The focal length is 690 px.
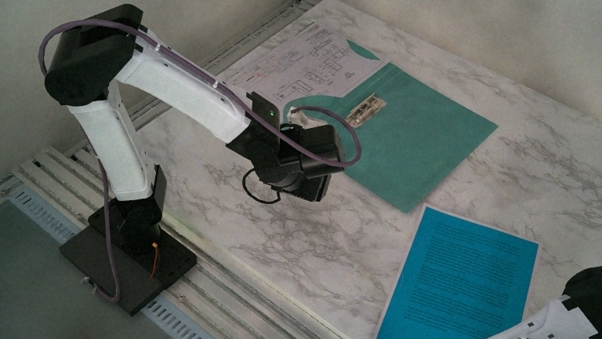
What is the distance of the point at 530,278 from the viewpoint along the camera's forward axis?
1115 millimetres

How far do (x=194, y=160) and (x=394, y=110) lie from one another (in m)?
0.413

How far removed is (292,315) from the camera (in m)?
1.085

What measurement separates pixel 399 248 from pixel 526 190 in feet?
0.907

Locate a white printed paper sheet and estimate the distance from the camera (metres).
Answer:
(246, 78), 1.426 metres

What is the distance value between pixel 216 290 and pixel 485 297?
0.429 metres

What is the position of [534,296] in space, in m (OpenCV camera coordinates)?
(0.374, 0.202, 1.095)

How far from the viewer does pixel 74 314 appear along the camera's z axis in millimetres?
1061

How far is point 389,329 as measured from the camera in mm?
1047

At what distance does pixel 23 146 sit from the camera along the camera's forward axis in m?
1.255

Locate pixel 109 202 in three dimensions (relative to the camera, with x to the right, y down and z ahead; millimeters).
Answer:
(-331, 56, 1182)

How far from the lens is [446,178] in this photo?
4.136 feet

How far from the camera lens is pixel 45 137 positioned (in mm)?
1286

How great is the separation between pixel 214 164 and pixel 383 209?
0.325 metres

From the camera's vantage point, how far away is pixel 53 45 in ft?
3.925

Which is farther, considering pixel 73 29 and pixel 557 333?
pixel 73 29

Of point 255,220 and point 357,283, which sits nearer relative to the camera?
point 357,283

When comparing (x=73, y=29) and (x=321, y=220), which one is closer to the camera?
(x=73, y=29)
